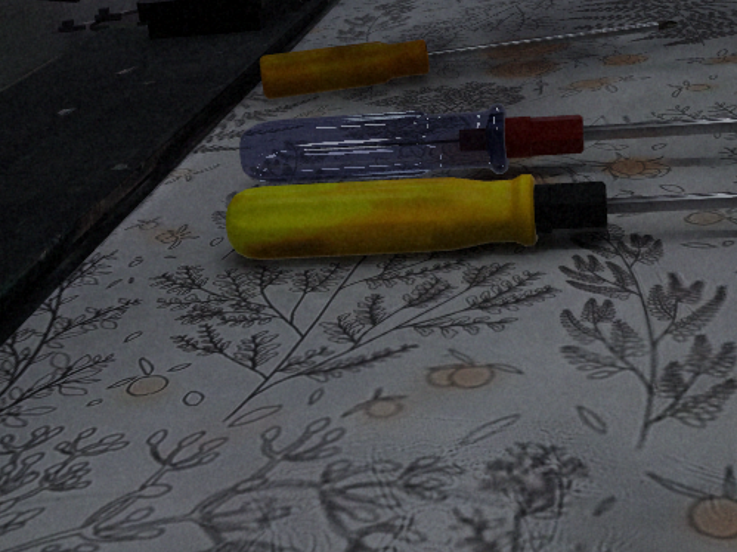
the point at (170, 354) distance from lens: 27 cm
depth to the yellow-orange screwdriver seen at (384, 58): 49 cm
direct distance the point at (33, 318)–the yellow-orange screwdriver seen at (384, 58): 23 cm
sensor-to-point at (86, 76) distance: 59 cm
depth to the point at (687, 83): 44 cm
